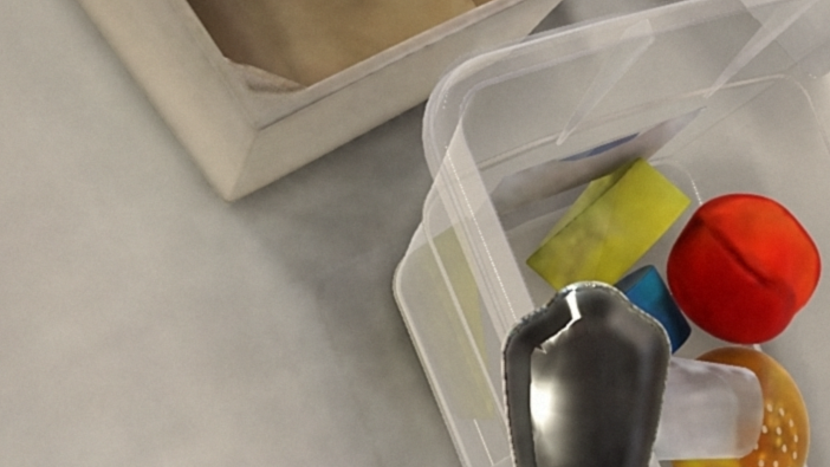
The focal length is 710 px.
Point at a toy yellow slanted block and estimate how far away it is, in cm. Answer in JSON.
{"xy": [607, 205], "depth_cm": 26.9}
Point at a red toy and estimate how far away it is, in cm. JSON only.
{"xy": [776, 272], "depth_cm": 26.6}
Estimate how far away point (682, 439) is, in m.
0.253
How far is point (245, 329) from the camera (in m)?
0.230
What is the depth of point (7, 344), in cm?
20.0
